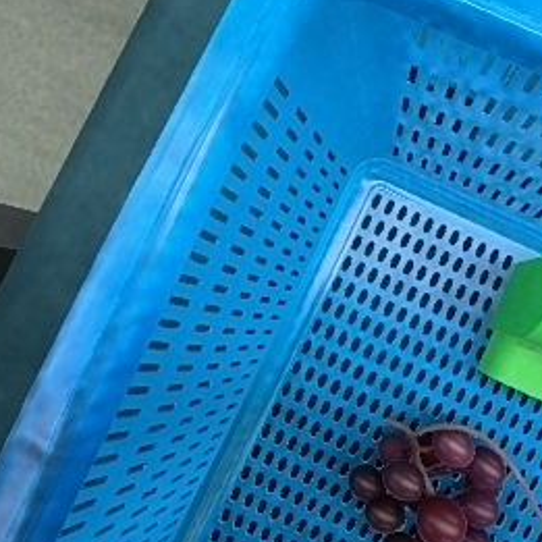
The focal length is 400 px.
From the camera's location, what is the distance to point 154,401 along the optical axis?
0.142 m

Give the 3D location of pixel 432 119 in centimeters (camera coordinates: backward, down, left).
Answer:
(-14.7, -6.0, -6.6)

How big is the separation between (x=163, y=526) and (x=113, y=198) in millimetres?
165

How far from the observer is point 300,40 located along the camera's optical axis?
0.415 ft

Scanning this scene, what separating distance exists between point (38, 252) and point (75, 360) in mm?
150

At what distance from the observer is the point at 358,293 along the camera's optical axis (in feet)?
0.651

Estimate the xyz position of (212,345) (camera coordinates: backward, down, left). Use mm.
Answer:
(-156, 28, 17)

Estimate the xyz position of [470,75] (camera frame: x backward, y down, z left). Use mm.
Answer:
(-119, -64, -66)

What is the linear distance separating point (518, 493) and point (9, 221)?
0.549 metres

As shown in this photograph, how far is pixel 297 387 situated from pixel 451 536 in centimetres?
9.7

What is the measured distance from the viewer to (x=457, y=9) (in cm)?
10.4

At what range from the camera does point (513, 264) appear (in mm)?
176

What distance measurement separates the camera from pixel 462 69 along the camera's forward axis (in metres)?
0.119

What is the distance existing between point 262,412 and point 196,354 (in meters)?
0.076

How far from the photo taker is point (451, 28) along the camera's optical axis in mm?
109

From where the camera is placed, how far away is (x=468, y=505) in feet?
0.520

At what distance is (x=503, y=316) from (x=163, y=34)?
233 mm

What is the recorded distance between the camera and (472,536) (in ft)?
0.514
